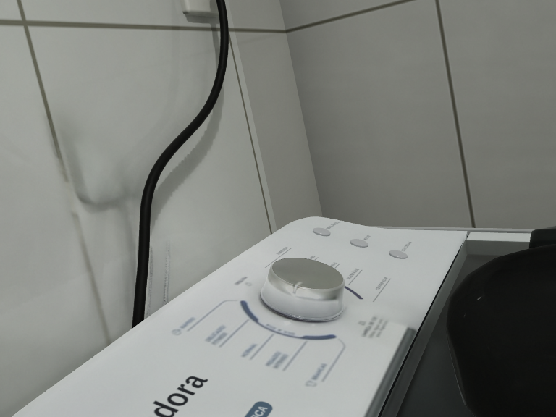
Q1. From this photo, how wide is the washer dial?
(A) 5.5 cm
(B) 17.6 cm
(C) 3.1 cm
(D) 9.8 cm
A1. (A) 5.5 cm

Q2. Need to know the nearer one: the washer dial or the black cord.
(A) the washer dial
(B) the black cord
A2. (A) the washer dial

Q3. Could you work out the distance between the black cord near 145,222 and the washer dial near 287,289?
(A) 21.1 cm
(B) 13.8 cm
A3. (B) 13.8 cm

